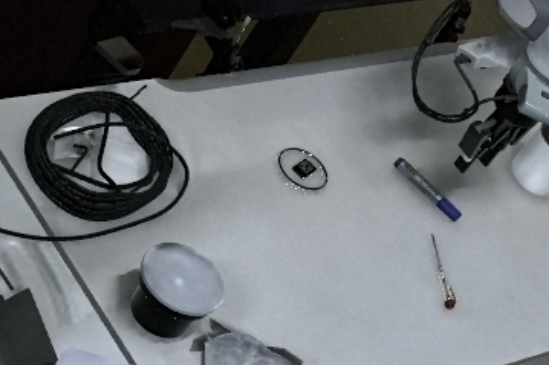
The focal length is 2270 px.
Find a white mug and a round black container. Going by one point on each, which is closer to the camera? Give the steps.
White mug: pixel (539, 162), depth ≈ 350.8 cm
Round black container: pixel (190, 280), depth ≈ 289.3 cm
Depths: 289.3 < 350.8
Closer to the camera: round black container
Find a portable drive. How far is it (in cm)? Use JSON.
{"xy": [17, 332], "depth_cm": 278.8}
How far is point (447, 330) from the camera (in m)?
3.230
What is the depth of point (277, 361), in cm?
297.7
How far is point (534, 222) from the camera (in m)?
3.506
